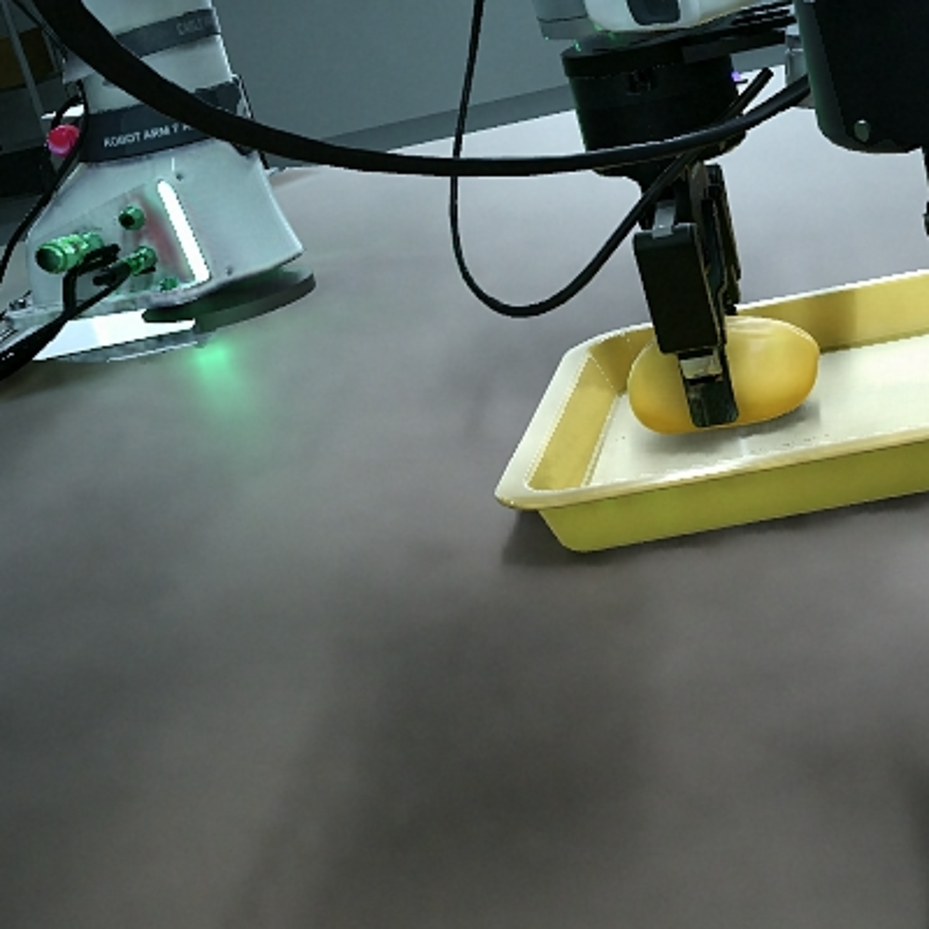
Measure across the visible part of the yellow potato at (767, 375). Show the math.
True size: about 4.7 cm
Edges: (763, 420), (774, 321)
Size in pixels = sqrt((774 - 763)^2 + (420 - 321)^2) = 100 px
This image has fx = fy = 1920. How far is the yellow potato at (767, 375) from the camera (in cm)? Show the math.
Distance = focal length * true size / size in pixels = 1920 * 4.7 / 100 = 90.2 cm
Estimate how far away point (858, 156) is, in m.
1.510
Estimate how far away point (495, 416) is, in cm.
105.1
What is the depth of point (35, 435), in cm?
123.8
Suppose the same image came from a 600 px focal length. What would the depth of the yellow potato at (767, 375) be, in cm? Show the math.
Distance = focal length * true size / size in pixels = 600 * 4.7 / 100 = 28.2 cm
